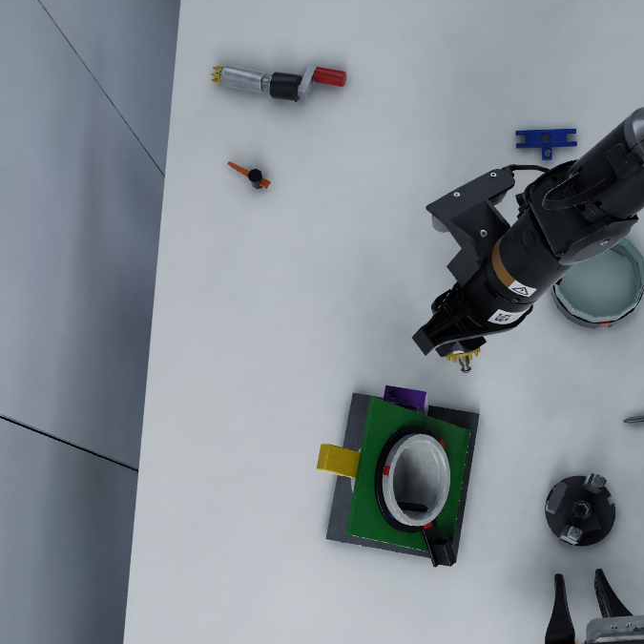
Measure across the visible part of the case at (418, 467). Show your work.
Actual span ≈ 7.9 cm
Opposite edges: (407, 524), (425, 434)
Apparent span = √((425 − 407)² + (524 − 434)²) = 92 px
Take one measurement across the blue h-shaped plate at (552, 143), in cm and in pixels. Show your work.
Actual span ≈ 6.2 cm
Opposite edges: (516, 145), (577, 143)
Apparent span = √((577 − 516)² + (145 − 143)²) = 61 px
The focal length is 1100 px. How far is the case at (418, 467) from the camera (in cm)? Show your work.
Depth = focal length × actual span / apparent span = 1100 × 7.9 / 92 = 94.5 cm
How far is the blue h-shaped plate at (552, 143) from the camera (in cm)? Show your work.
Depth = focal length × actual span / apparent span = 1100 × 6.2 / 61 = 111.8 cm
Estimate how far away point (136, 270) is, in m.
1.415
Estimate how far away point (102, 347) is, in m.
1.286
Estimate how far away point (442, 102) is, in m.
1.145
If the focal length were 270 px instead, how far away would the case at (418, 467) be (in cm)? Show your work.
Depth = focal length × actual span / apparent span = 270 × 7.9 / 92 = 23.2 cm
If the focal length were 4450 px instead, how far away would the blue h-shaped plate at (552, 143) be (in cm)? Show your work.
Depth = focal length × actual span / apparent span = 4450 × 6.2 / 61 = 452.3 cm
